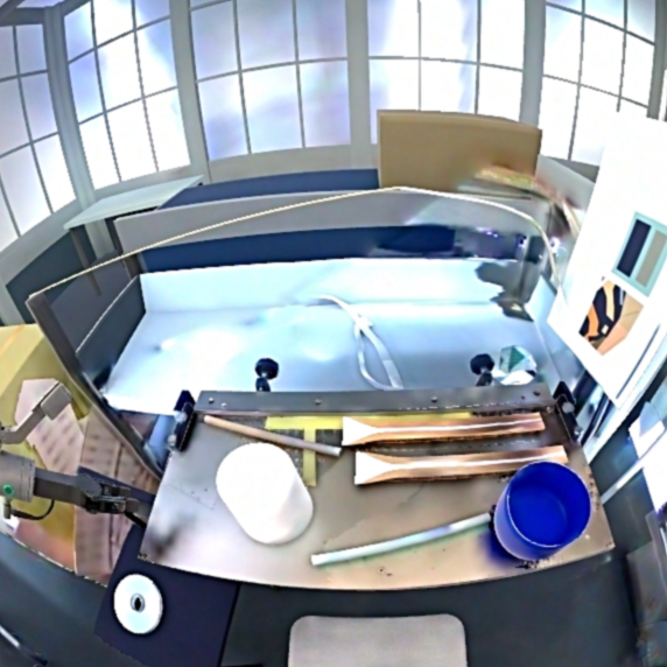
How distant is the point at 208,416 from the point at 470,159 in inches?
42.60

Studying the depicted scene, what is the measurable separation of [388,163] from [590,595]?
1721 mm

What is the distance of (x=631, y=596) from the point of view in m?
0.678

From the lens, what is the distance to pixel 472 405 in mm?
517

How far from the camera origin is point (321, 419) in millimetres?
542

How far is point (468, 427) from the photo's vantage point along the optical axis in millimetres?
483

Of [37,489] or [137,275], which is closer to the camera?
[37,489]

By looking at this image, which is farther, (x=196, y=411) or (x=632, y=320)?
(x=196, y=411)

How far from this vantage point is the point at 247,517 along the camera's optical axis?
34.2cm

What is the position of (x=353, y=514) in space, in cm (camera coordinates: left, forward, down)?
(-2.3, 41.4, 23.6)

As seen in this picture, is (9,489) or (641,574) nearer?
(9,489)

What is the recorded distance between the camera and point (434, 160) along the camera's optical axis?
40.54 inches

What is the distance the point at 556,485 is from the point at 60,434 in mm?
1256

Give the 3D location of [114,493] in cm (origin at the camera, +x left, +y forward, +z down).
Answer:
(31.8, 39.8, 22.4)

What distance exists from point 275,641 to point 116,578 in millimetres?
582

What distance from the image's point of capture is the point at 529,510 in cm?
37.3

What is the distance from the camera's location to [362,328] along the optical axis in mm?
1010

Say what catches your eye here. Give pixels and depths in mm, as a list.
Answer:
- thin rectangular panel (648, 168): 290 mm
- long brown strip (472, 429): 479 mm
- loose white strip (358, 320): 1034 mm
- blue round container (535, 510): 371 mm
- white cylinder (265, 511): 335 mm
